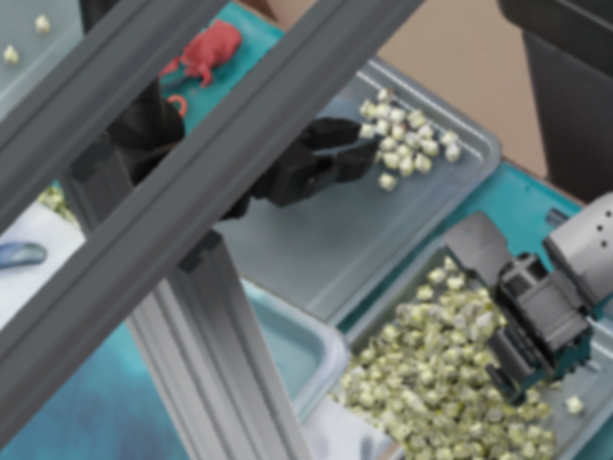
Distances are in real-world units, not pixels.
(1) How far from point <527, 78> is point <336, 428>? Reply in plain English.
Solution: The 3D distance between point <336, 428> and point <527, 78> comes to 5.2ft.
(2) I need the actual distance from point <493, 2> to point <146, 421>, not the on-screen one. Reply in plain English.
Solution: Point <493, 2> and point <146, 421> are 5.6ft apart.
(3) Checking: how far is point <232, 236> from point <78, 95>? Reply in plain English.
Solution: Measured point to point, point <232, 236> and point <78, 95> are 3.9ft apart.
(4) What distance separates point <336, 428> from the camera? Reply in plain English.
Solution: The range from the camera to point <336, 428> is 7.5ft.
